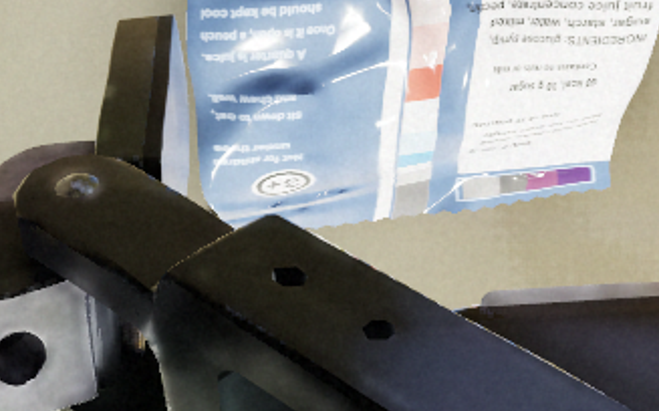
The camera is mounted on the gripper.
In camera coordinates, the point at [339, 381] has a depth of 8 centimetres.
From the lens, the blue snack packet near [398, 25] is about 17 centimetres away.
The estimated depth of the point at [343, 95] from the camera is 18 centimetres.
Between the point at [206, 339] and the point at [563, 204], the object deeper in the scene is the point at [563, 204].
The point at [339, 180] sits 20 centimetres from the camera.
